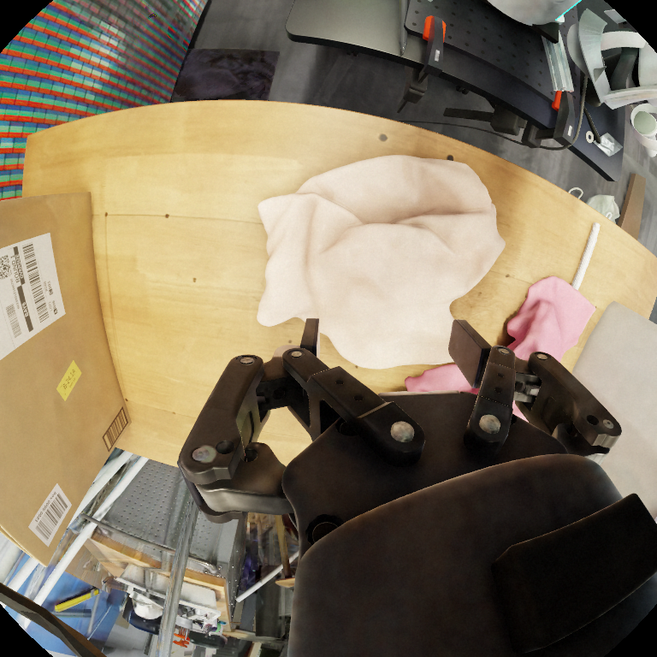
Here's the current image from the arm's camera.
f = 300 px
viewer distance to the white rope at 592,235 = 11.5 inches
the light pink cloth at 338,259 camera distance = 10.4 inches
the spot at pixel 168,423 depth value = 17.0 inches
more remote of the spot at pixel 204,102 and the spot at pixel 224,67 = The spot at pixel 224,67
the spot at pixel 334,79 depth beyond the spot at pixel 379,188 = 24.5 inches
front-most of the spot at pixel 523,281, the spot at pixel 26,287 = The spot at pixel 26,287
